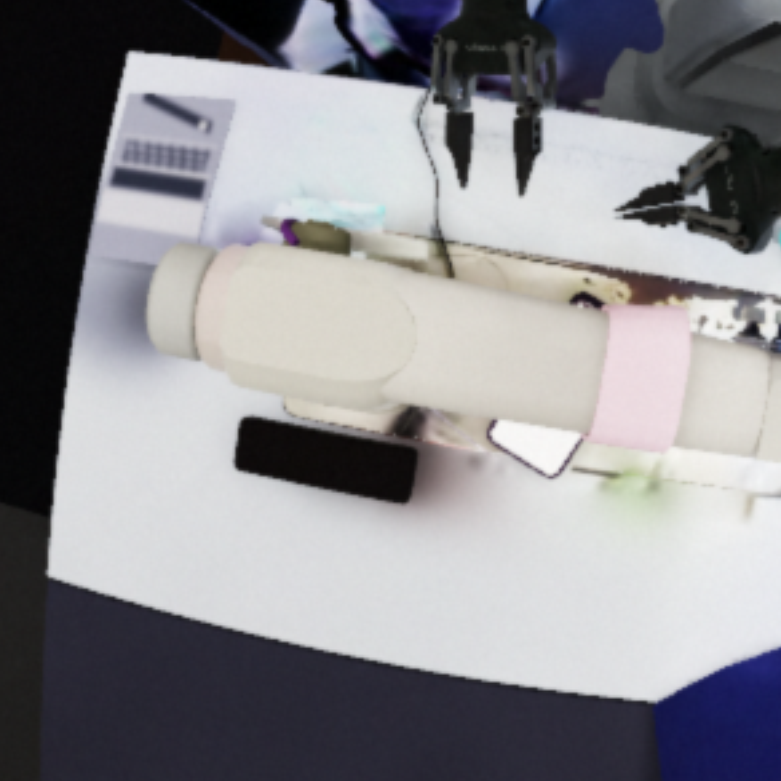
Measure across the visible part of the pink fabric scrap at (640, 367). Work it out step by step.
Physical size ≈ 9.1 cm
Edge pixels: (627, 449), (650, 305)
Size in the image = √((650 - 627)² + (449 - 305)²) = 146 px
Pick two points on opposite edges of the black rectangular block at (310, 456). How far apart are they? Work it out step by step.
Physical size ≈ 16.5 cm
Edge pixels: (235, 442), (414, 476)
Size in the image = √((414 - 235)² + (476 - 442)²) = 182 px
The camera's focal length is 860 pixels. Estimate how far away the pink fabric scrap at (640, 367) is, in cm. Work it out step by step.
Distance from the camera = focal length × physical size / size in the image = 860 × 9.1 / 146 = 53.6 cm
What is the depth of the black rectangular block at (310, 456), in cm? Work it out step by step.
Distance from the camera = focal length × physical size / size in the image = 860 × 16.5 / 182 = 78.0 cm
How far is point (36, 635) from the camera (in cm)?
153.5
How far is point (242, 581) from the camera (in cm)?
77.5
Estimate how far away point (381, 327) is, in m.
0.52
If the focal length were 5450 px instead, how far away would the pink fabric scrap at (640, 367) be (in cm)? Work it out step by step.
Distance from the camera = focal length × physical size / size in the image = 5450 × 9.1 / 146 = 339.7 cm
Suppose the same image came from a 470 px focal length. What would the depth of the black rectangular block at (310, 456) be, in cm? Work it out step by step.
Distance from the camera = focal length × physical size / size in the image = 470 × 16.5 / 182 = 42.6 cm
